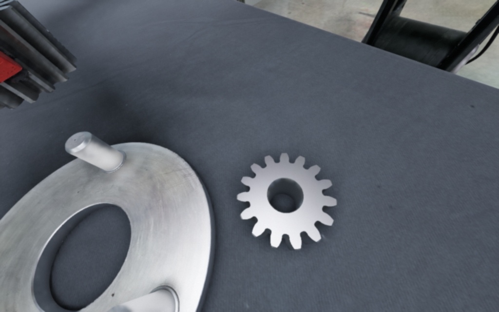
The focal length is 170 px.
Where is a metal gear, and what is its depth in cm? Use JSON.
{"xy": [306, 211], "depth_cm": 6.9}
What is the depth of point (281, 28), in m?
0.188
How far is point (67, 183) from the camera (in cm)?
11.1
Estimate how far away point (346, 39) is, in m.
0.164
